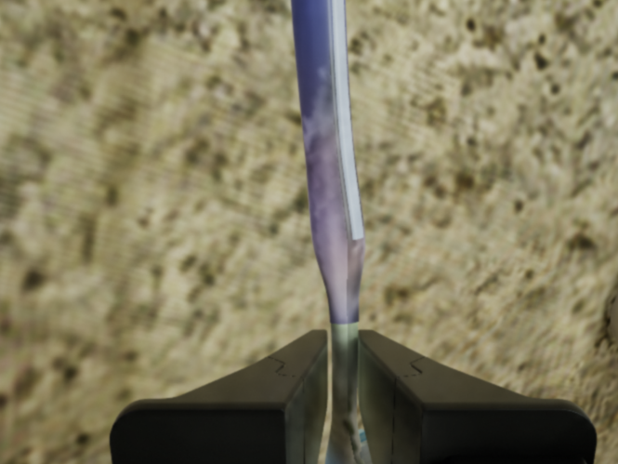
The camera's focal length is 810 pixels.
Which one is more in the foreground, the spot at pixel (327, 259) or the spot at pixel (393, 423)? Return JSON. -> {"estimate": "spot at pixel (393, 423)"}
I'd like the distance from the camera to the spot at pixel (254, 446). Answer in cm. Return JSON. -> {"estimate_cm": 13.3}
What's the as-the-crow-flies distance from the spot at pixel (461, 422) to the spot at pixel (327, 259) (cm)? Return JSON. -> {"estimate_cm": 6.7}
